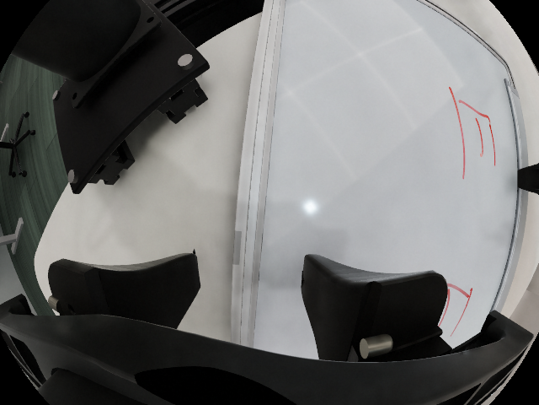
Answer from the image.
The gap from the gripper tips to the spot at (140,207) is around 3.9 inches.
The side offset from the fingertips to the spot at (77,209) works out to 6.8 inches left.
Lining my fingers up with the spot at (146,153) takes a sideways move of 3.2 inches left.
